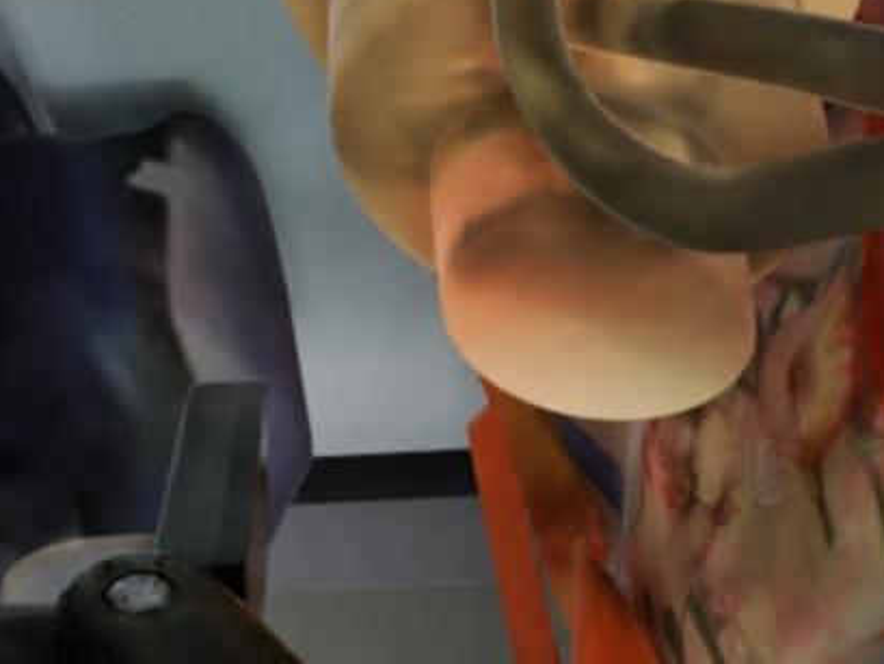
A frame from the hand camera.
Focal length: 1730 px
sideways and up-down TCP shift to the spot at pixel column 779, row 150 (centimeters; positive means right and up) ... 2.3, 2.0
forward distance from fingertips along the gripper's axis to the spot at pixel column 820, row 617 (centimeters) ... 8.2
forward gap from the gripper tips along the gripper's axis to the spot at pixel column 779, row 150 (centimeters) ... 3.5
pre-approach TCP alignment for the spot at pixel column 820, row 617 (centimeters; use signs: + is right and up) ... 5.0, -7.1
